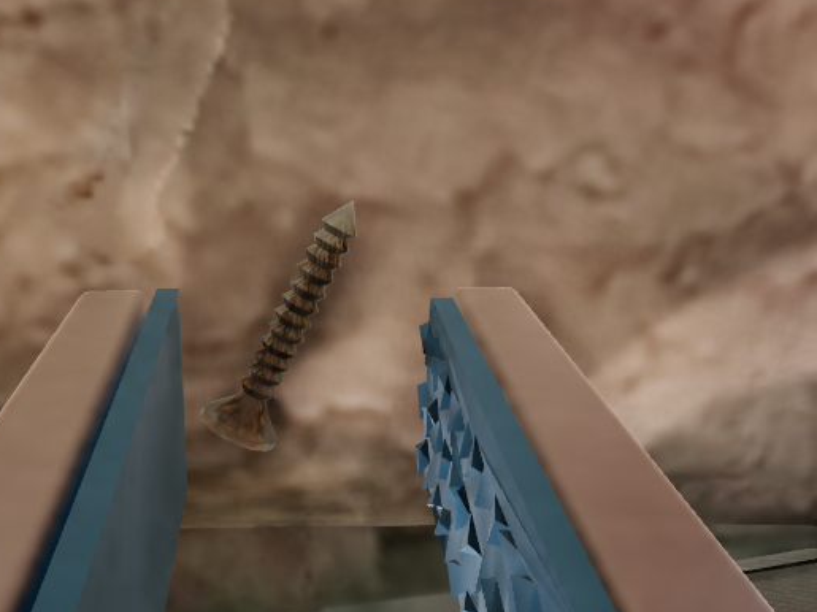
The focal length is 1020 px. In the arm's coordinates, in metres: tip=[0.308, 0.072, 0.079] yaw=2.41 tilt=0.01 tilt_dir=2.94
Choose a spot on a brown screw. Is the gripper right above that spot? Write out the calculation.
Brown screw: at (243, 425)
Going straight down, the gripper lands at: (297, 343)
Offset right in the image ~ -0.006 m
Offset up in the image ~ -0.008 m
Image right, in the arm's axes = (cos(yaw), sin(yaw)) = (cos(2.41), sin(2.41)) = (-0.744, 0.668)
Image up, in the arm's axes = (-sin(yaw), cos(yaw)) = (-0.668, -0.744)
Move = offset right * image right + offset up * image up = -0.006 * (-0.744, 0.668) + (-0.008) * (-0.668, -0.744) = (0.010, 0.002) m
Goal = tip + move = (0.308, 0.072) + (0.010, 0.002) = (0.318, 0.074) m
Length of the move = sqrt(0.010**2 + 0.002**2) = 0.010 m
Lined up (within 0.02 m)? 0.010 < 0.02, so yes
